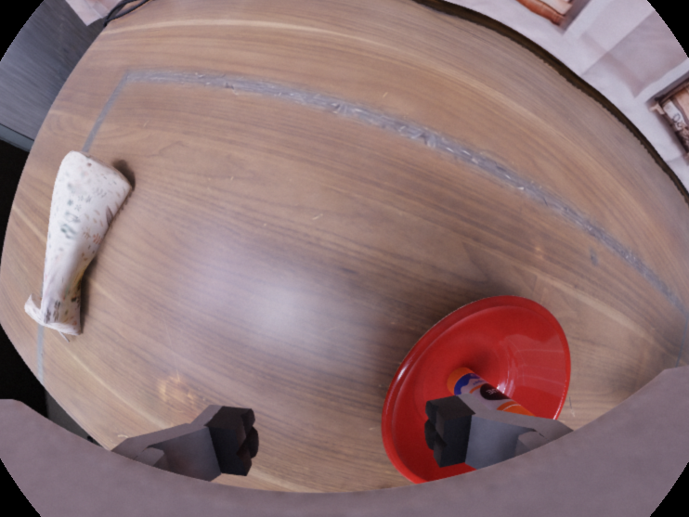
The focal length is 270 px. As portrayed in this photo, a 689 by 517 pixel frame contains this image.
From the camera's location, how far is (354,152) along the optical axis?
0.717ft

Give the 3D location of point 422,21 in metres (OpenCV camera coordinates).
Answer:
(0.093, -0.282, 0.231)

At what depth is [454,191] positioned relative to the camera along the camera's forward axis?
0.218 metres

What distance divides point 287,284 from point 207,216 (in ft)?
0.301

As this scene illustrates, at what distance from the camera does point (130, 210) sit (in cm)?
21.3

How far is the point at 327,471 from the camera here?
201mm

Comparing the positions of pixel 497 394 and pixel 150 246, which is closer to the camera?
pixel 497 394

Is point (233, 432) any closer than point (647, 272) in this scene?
Yes

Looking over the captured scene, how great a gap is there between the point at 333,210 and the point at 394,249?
57 millimetres

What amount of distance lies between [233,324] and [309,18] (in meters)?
0.335

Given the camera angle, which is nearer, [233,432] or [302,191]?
[233,432]

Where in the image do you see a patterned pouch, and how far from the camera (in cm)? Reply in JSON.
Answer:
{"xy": [97, 183], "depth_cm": 17.7}

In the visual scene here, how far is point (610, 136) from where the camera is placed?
0.752 feet

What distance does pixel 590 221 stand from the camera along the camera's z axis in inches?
8.66

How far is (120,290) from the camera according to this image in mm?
208

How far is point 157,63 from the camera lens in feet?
0.735

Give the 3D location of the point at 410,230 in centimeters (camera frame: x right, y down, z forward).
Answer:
(5.3, -2.2, 21.5)

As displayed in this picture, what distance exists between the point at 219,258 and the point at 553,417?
0.313 metres
